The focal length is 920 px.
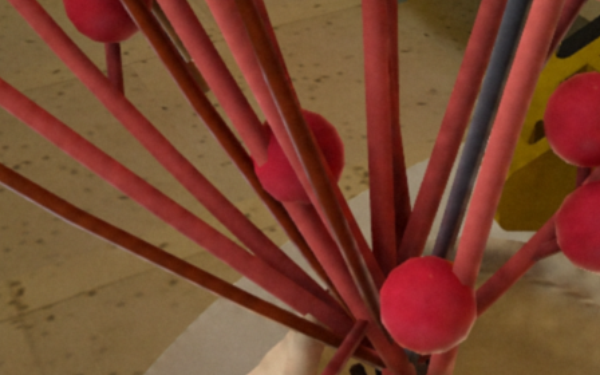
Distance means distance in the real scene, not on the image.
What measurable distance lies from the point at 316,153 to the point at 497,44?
28 millimetres

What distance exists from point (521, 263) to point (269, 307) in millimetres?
39

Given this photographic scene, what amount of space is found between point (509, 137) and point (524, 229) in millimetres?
96

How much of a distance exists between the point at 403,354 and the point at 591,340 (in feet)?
0.154

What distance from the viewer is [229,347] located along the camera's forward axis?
1.109ft

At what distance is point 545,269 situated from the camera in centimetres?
15.4

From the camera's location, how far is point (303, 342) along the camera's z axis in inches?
5.54

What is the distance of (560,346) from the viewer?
185 mm

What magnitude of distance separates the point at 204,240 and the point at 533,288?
0.060 metres

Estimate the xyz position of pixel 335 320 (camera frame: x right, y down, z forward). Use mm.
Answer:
(6, 21, 145)

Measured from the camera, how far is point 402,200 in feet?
0.470

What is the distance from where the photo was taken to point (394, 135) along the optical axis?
0.466ft

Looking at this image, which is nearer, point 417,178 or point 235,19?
point 235,19

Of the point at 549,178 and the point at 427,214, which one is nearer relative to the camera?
the point at 427,214

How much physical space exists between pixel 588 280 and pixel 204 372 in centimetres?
20.3

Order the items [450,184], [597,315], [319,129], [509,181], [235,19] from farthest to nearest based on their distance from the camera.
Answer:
[450,184] → [509,181] → [597,315] → [319,129] → [235,19]

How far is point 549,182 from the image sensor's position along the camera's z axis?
188 mm

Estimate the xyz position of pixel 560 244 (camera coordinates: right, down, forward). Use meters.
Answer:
(0.037, 0.008, 0.130)

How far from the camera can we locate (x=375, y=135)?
132 mm

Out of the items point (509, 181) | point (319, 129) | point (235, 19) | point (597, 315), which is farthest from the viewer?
point (509, 181)

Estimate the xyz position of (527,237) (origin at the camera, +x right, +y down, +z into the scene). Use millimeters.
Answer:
(95, 21, 382)

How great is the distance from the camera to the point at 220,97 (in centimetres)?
12.5

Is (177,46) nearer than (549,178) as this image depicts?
Yes
